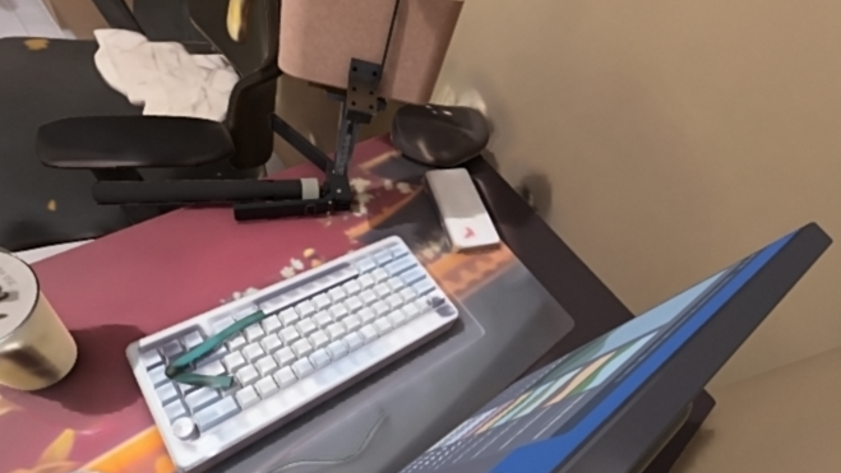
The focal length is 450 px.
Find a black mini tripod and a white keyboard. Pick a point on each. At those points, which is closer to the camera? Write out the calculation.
Black mini tripod: pixel (337, 189), depth ≈ 57.2 cm
White keyboard: pixel (312, 307), depth ≈ 47.4 cm
Depths: 47.4 < 57.2
Answer: white keyboard
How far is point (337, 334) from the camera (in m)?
0.464
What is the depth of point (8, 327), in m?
0.313
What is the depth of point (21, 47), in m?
0.908
